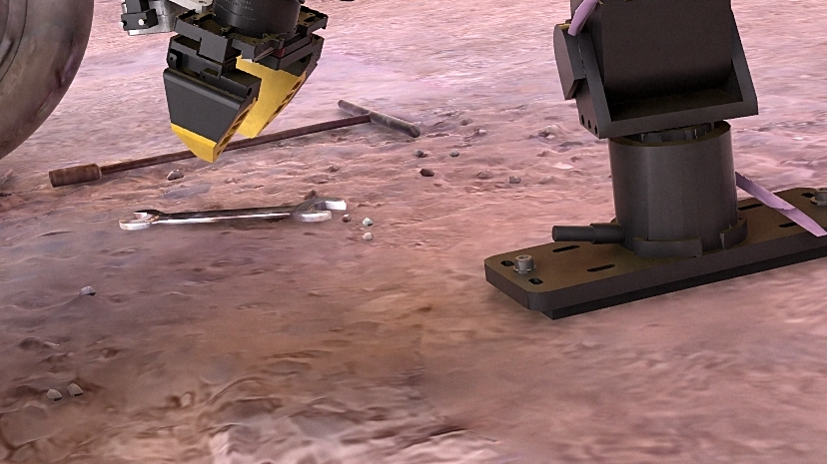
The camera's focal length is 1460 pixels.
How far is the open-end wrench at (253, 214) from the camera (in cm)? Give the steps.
Real size ≈ 16.1 cm
Edges: (119, 224), (346, 208)
Size in pixels = √((346 − 119)² + (224 − 208)²) = 228 px
Depth = focal length × real size / size in pixels = 1460 × 16.1 / 228 = 103.1 cm
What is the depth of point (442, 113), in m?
1.237
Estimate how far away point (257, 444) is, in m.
0.650
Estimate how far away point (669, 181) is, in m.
0.740
